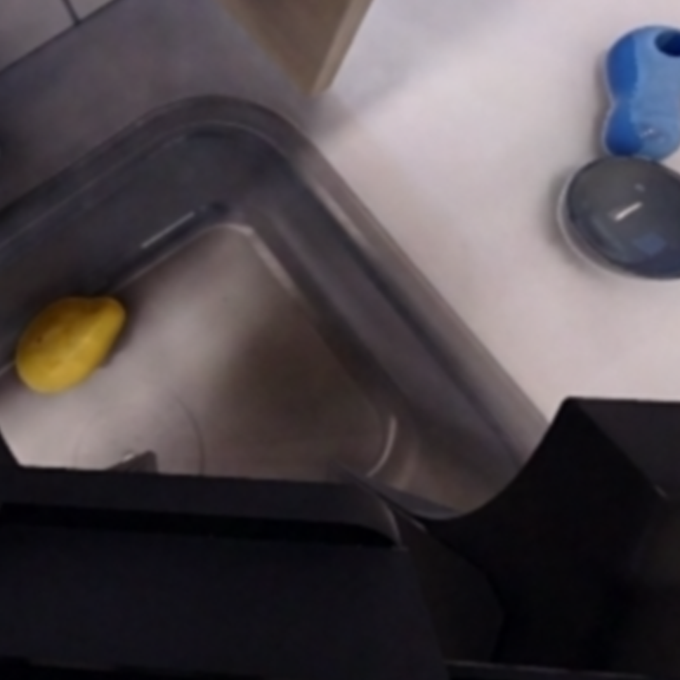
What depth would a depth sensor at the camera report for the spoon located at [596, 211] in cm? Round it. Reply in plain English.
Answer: The distance between the camera and the spoon located at [596, 211] comes out to 17 centimeters.
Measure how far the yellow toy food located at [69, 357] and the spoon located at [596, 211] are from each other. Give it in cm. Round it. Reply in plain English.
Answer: The distance from the yellow toy food located at [69, 357] to the spoon located at [596, 211] is 18 centimeters.
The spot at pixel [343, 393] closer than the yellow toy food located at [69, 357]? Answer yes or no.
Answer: No
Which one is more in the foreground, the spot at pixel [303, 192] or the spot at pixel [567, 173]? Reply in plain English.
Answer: Of the two, the spot at pixel [303, 192] and the spot at pixel [567, 173], the one nearest the camera is the spot at pixel [303, 192].
